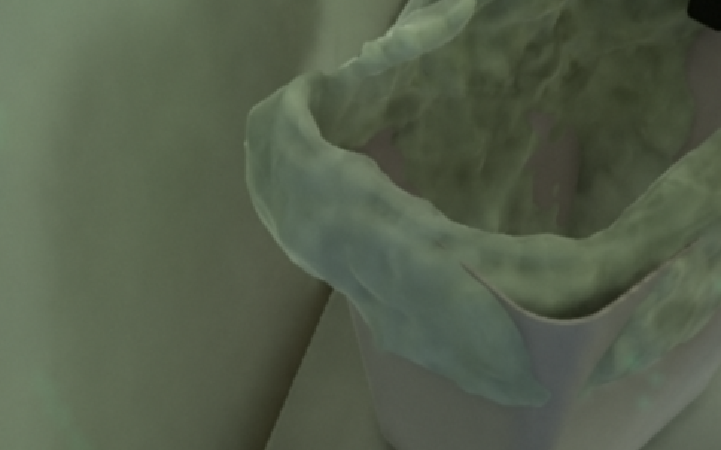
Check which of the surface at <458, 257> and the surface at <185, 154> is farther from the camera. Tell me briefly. Probably the surface at <185, 154>.
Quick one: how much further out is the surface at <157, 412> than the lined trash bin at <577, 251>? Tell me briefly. The gap is 164 mm.
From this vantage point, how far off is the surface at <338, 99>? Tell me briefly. The depth is 403 mm.
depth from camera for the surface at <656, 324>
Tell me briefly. The depth is 350 mm.
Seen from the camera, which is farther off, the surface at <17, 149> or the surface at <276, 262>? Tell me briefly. I'd go with the surface at <276, 262>.
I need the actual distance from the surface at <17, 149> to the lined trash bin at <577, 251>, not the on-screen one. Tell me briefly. Best guess: 201 mm.
